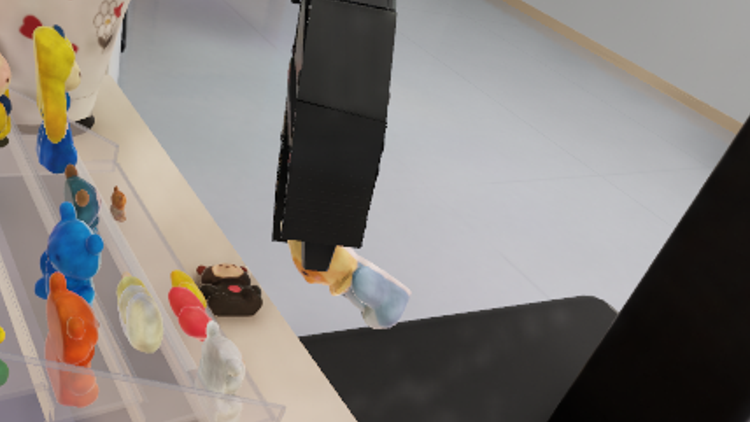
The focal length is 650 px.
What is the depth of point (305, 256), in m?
0.21
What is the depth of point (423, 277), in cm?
138.1
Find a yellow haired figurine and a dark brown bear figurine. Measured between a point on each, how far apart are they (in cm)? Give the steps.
Yellow haired figurine: pixel (46, 39), depth ≈ 42.8 cm
Dark brown bear figurine: pixel (219, 281), depth ≈ 47.1 cm
Offset across the image ≈ 19.0 cm
Depth offset = 47.1 - 42.8 = 4.3 cm
Total distance = √(offset across the image² + depth offset²) = √(19.0² + 4.3²) = 19.5 cm
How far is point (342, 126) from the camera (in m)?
0.19
